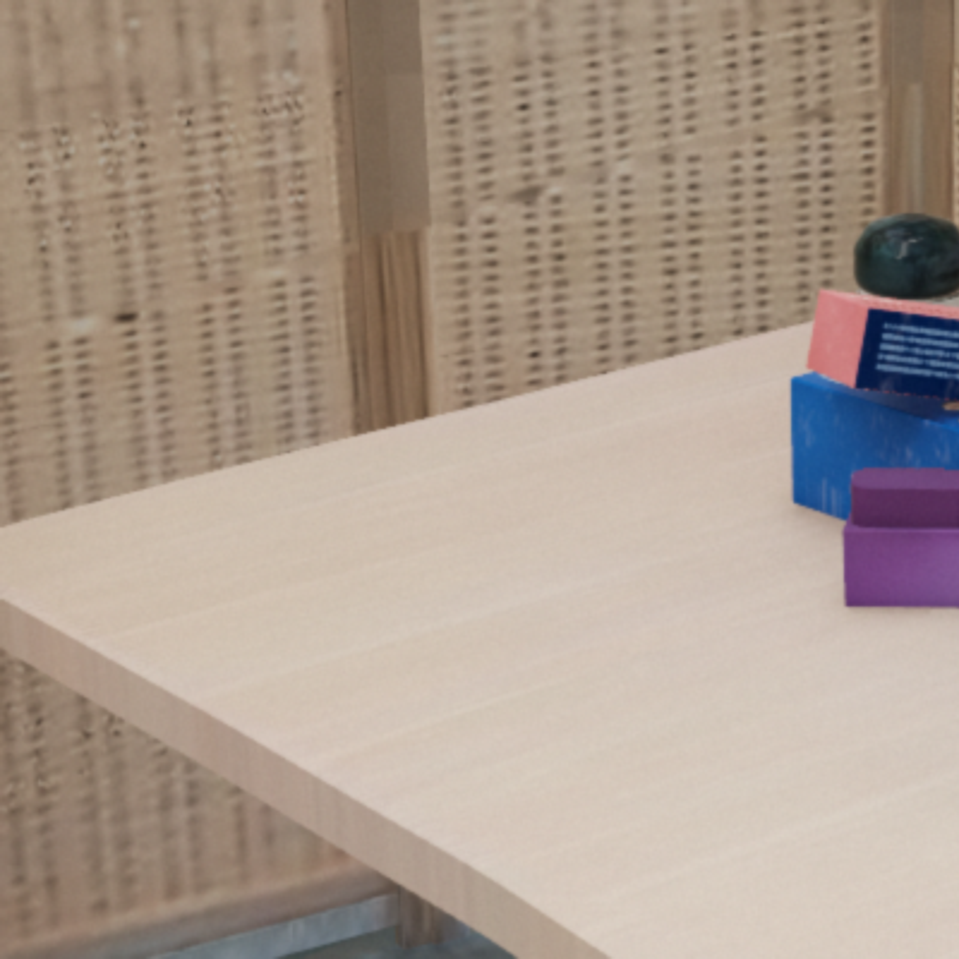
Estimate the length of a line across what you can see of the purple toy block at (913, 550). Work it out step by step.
Physical size ≈ 6.3 cm
Edges: (913, 468), (913, 606)
Size in the image = 606 - 468 = 138 px
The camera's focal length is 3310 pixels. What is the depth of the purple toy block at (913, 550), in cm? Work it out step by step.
Distance from the camera = focal length × physical size / size in the image = 3310 × 6.3 / 138 = 151.1 cm
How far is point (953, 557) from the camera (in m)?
1.504
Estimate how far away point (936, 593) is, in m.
1.511
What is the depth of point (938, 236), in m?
1.767
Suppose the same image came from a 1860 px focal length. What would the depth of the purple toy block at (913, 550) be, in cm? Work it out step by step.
Distance from the camera = focal length × physical size / size in the image = 1860 × 6.3 / 138 = 84.9 cm
